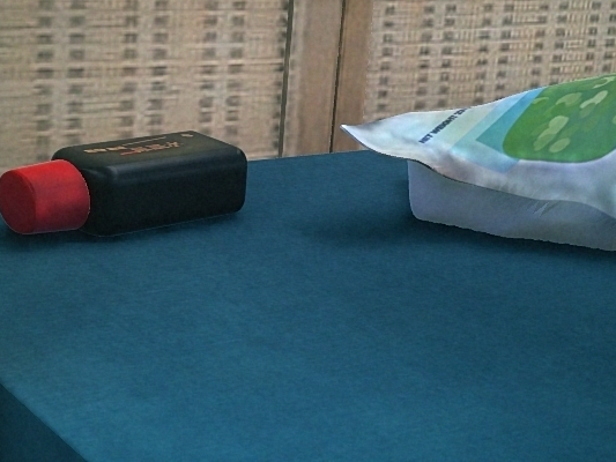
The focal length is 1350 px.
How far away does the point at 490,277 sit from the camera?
1.793 ft

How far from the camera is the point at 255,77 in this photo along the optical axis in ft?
3.35

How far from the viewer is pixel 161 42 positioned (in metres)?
0.97

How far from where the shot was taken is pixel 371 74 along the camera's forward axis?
3.534 ft

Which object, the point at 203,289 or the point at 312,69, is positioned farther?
the point at 312,69

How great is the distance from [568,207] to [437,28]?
54.7 centimetres

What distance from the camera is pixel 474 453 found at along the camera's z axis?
396 millimetres

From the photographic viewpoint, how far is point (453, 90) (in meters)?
1.13

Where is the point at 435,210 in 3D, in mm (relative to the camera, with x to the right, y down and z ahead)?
(57, -9, 602)

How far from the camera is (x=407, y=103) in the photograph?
1.11m

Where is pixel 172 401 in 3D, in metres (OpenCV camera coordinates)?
(-0.041, 0.052, 0.412)

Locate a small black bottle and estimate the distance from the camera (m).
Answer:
(172, 163), 0.561 m

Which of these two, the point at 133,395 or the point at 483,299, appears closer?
the point at 133,395

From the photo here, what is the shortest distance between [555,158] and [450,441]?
0.693 ft

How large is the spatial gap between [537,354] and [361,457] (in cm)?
11.1

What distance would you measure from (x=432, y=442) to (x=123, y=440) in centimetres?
9.1

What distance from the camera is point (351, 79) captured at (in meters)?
1.06

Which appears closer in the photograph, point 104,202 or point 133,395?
point 133,395
